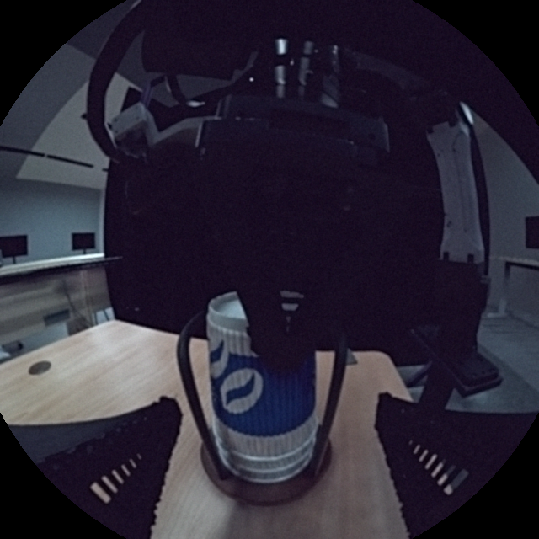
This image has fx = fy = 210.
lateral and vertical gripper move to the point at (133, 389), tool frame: Left 17 cm and down 10 cm.
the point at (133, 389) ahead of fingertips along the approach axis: 11 cm.
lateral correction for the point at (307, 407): Right.
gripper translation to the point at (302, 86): Right 1 cm, up 15 cm and forward 1 cm.
